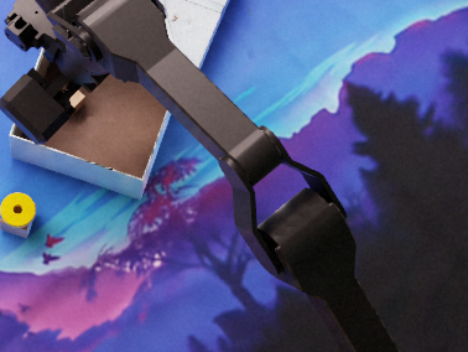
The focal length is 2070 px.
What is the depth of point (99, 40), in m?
1.841
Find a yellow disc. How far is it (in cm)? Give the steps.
Position in the image: (5, 205)
Endpoints: (0, 210), (35, 210)
Size in the image = 35 − 0 = 35 px
Actual size ≈ 3.7 cm
Depth = focal length × actual size / size in the image = 2070 × 3.7 / 35 = 218.8 cm
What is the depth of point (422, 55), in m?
2.235
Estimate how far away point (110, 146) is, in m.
2.188
